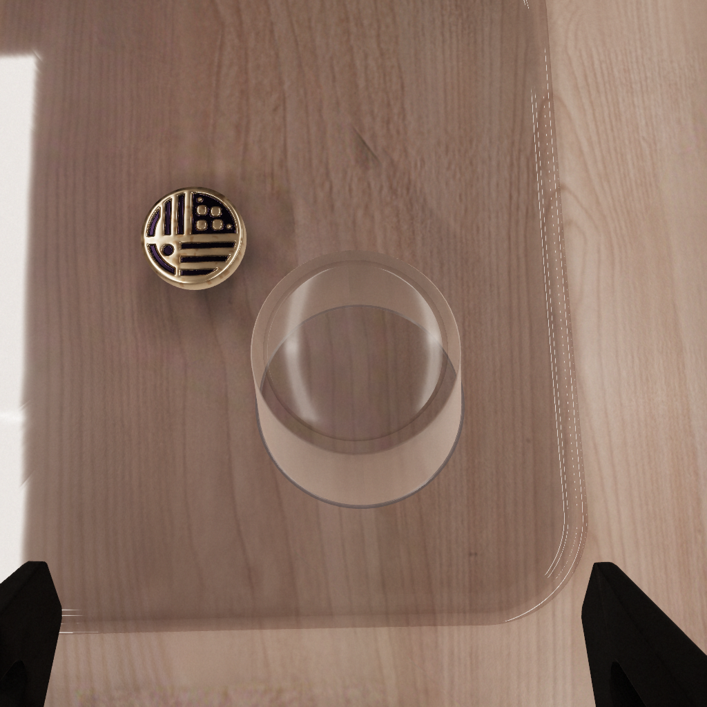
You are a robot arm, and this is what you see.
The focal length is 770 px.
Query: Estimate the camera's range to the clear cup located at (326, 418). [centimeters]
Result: 16.9 centimetres.
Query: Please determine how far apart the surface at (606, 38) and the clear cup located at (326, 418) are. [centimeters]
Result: 20.6 centimetres.
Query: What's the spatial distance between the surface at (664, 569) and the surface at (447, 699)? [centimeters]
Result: 8.3 centimetres.
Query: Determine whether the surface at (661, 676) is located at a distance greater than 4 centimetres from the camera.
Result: Yep.
